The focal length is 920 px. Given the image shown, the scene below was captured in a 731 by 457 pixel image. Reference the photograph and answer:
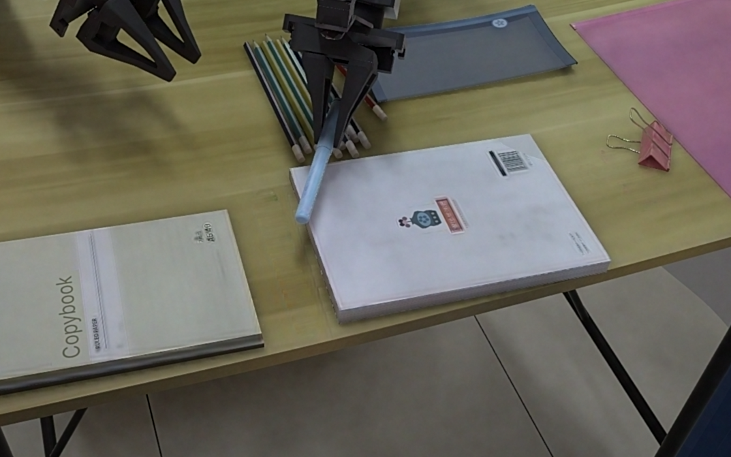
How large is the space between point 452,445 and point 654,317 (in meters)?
0.486

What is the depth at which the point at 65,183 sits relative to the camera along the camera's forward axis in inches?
31.76

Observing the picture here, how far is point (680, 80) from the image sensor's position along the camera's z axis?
37.92 inches

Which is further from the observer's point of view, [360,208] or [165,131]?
[165,131]

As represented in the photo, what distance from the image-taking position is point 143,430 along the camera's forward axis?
1478mm

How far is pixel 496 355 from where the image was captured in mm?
1630

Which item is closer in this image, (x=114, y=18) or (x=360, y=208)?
(x=114, y=18)

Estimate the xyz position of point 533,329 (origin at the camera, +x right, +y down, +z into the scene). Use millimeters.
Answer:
(305, 185, 1673)

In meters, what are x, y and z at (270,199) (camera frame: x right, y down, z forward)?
(-0.085, -0.026, 0.816)

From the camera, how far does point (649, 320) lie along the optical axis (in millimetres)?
1706

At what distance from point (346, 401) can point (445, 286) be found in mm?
845

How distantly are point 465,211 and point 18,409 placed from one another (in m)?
0.396

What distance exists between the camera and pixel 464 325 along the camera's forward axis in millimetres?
1669

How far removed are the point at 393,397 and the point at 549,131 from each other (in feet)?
2.509

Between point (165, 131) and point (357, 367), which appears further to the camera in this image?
point (357, 367)

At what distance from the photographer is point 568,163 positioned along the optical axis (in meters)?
0.874

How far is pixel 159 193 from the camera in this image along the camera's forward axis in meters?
0.809
